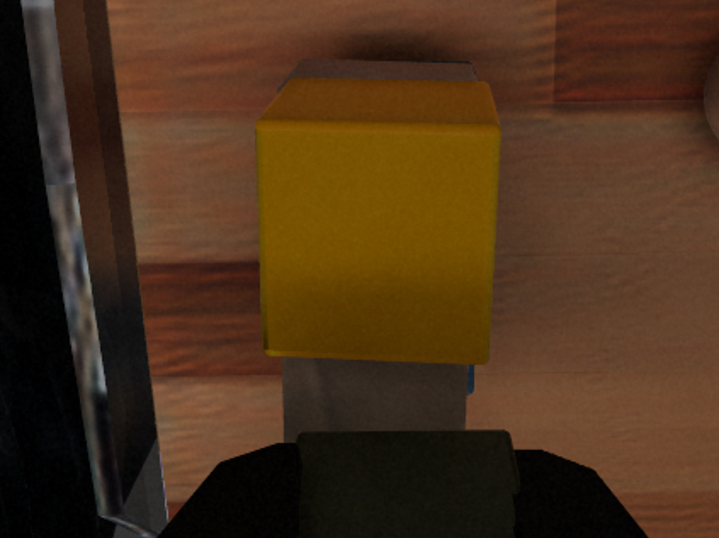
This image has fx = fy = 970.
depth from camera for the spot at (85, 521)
About 44.8 cm.

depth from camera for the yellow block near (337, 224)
About 11.4 cm.

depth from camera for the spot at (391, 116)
About 11.2 cm.

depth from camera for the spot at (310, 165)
About 11.2 cm.

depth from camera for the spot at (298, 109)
About 11.6 cm.

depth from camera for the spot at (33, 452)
About 42.4 cm.

